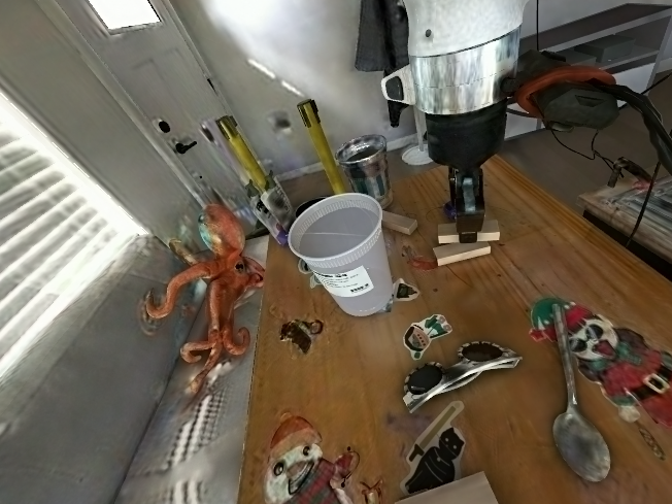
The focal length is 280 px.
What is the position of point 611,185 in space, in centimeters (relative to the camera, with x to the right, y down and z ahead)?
(72.8, -18.0, 68.2)

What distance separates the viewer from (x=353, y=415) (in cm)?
31.5

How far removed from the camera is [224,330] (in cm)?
104.0

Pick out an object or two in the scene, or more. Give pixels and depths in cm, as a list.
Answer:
- metal spoon [581,435]: 23.6 cm
- silver metal cup [358,164]: 45.9 cm
- white sunglasses [492,354]: 28.7 cm
- translucent plastic bucket [339,229]: 40.0 cm
- barrier post [321,145]: 128.6 cm

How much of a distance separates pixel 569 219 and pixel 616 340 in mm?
185

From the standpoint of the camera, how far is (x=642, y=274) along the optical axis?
0.30 meters

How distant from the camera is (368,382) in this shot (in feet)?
1.09

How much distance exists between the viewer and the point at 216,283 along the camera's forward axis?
108.4 centimetres

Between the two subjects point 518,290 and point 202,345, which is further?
point 202,345

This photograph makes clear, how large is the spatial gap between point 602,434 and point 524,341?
90mm

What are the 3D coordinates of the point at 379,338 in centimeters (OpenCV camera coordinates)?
(5.7, 10.9, 36.3)

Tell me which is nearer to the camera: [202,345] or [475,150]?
[475,150]

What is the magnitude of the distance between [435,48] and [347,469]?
0.38 meters

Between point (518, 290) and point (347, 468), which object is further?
point (518, 290)

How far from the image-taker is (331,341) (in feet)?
1.26

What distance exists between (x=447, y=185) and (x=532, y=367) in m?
0.35

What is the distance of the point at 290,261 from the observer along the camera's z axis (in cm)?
53.0

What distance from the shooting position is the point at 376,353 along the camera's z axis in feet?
1.16
